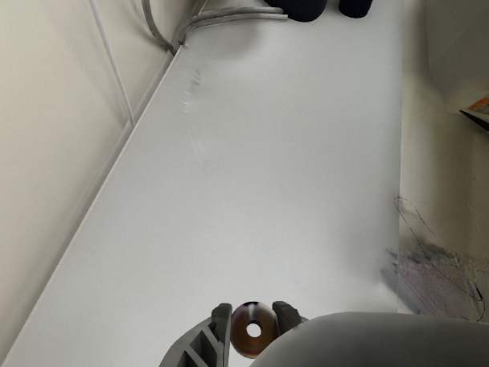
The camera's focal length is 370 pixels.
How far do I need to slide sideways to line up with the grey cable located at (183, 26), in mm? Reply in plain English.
66 mm left.
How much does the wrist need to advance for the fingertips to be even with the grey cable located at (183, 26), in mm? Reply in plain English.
Something like 318 mm.
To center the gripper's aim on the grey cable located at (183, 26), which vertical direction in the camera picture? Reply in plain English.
Up, toward the grey cable located at (183, 26).
